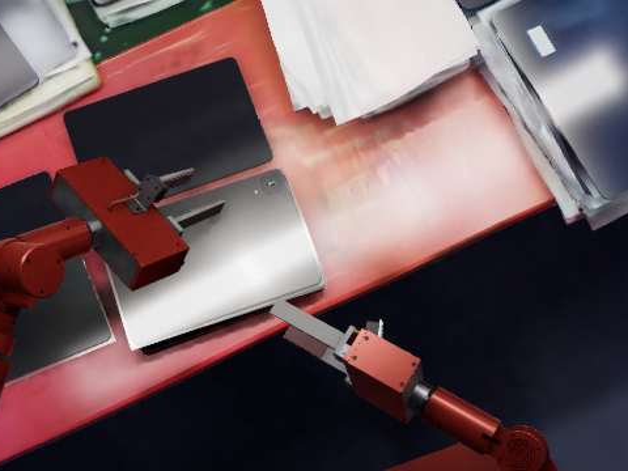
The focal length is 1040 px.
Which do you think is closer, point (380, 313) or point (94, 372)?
point (94, 372)

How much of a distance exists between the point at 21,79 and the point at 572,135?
0.712 m

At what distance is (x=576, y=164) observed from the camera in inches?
51.35

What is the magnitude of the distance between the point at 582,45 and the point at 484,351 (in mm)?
871

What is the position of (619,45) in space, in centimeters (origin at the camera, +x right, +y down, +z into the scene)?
(38.8, -24.2, 134.2)

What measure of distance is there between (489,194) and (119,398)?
0.543 m

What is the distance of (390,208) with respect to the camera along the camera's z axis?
1366mm

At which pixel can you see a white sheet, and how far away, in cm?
[284,43], 133.8 cm

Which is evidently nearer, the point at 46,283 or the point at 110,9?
the point at 46,283

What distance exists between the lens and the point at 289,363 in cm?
206.0

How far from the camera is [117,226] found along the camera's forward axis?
1.166 meters

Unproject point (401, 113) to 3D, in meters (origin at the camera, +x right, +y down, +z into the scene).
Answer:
(0.117, -0.164, 1.406)

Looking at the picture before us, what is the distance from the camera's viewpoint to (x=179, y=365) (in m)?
1.300

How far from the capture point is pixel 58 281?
1.041 m

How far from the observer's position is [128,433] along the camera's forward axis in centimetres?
201.2

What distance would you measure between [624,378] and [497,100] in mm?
874

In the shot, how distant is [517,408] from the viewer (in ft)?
6.699

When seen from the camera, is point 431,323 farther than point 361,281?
Yes
